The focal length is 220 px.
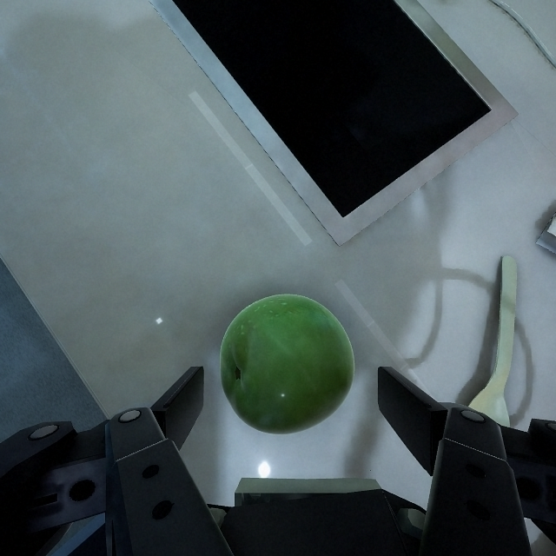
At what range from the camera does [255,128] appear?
0.172 meters

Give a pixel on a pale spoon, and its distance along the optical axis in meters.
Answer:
(493, 393), 0.152 meters

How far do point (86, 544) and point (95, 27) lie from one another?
1.176 meters

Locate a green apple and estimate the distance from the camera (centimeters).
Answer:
(282, 380), 9.0 centimeters

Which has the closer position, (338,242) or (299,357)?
(299,357)

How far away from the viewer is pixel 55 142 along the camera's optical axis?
0.552ft

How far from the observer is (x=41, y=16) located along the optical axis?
0.178 meters

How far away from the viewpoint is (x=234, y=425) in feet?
0.501

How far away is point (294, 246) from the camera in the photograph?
6.53 inches

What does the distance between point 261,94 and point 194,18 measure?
0.229 meters

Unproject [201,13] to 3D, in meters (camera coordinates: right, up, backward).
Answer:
(-0.078, 0.268, -0.224)

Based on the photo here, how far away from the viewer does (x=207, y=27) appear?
23.6 centimetres

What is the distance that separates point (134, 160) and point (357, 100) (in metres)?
0.269

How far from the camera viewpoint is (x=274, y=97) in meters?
0.455

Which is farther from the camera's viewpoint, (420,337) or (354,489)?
(420,337)

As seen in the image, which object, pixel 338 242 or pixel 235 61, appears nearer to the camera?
pixel 338 242

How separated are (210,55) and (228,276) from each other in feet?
0.589

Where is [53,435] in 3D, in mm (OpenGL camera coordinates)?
(-58, -40, -57)

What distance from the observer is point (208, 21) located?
0.233m
